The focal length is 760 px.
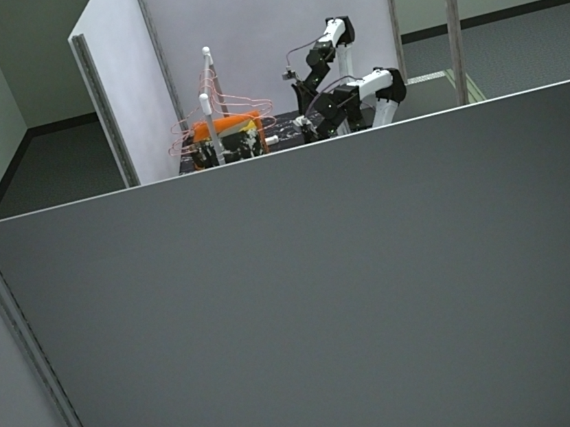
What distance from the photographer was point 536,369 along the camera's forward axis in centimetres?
148.6

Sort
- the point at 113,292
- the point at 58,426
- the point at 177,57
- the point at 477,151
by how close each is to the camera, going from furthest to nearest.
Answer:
the point at 177,57
the point at 58,426
the point at 113,292
the point at 477,151

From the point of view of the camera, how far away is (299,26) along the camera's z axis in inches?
132.29

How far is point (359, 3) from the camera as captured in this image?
3.321 meters

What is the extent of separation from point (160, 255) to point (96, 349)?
23.7 centimetres

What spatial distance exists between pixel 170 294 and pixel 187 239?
11.6 centimetres

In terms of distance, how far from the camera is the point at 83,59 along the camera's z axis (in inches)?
84.30

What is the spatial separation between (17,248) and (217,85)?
1.963 meters

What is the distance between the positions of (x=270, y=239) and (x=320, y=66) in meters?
1.675

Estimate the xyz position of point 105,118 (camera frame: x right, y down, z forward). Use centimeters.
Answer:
(-52.7, -27.8, 223.6)

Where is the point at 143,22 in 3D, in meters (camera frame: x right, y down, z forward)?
(-0.609, -0.821, 3.276)

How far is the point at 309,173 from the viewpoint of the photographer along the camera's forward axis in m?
1.227

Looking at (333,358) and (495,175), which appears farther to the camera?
(333,358)

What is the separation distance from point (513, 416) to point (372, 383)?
31.8 cm

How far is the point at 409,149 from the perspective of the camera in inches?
47.97

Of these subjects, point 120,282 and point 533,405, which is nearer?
point 120,282

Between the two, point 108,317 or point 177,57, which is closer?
point 108,317

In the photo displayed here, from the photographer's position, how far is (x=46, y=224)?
1238 millimetres

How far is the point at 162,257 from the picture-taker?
4.224 ft

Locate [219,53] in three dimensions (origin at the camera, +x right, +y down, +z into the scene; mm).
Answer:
(-291, -716, 3403)

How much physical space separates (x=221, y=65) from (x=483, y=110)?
237.2 centimetres

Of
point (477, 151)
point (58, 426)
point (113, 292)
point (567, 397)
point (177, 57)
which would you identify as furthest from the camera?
point (177, 57)

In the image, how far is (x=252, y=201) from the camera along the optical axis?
49.04 inches
